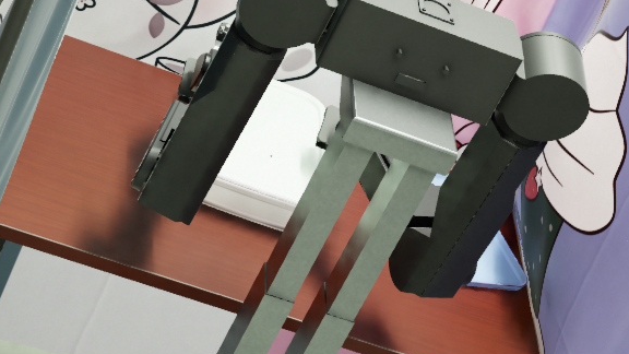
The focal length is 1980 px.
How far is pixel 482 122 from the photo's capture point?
9.030ft

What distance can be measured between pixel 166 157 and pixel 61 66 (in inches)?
25.70

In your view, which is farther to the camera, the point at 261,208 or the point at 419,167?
the point at 261,208

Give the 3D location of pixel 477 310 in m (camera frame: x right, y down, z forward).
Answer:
(0.276, 0.226, 3.349)

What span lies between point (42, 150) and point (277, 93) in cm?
48.6

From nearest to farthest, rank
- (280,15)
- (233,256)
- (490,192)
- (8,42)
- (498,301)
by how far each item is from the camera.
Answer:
1. (8,42)
2. (280,15)
3. (490,192)
4. (233,256)
5. (498,301)

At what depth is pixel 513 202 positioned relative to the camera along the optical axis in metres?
2.894

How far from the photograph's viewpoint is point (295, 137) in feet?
11.118

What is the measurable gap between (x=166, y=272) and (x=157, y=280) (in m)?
0.019

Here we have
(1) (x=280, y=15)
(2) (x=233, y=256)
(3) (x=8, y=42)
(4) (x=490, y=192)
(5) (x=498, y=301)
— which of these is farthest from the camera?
(5) (x=498, y=301)

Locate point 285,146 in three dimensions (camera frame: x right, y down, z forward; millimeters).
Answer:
(-49, -51, 3350)

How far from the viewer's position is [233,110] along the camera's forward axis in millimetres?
2758

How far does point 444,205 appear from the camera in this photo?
291.3 centimetres

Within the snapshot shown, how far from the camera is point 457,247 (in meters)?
2.928

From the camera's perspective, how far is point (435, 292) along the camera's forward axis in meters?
2.996

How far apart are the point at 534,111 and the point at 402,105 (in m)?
0.197

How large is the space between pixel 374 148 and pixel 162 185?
0.363 meters

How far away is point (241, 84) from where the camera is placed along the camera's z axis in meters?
2.732

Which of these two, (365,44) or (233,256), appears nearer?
(365,44)

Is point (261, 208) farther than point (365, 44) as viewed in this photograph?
Yes

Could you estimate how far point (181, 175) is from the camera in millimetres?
2835

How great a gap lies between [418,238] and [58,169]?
0.609 meters

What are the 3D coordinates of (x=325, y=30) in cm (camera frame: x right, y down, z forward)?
(1.6, -20.0, 269.4)
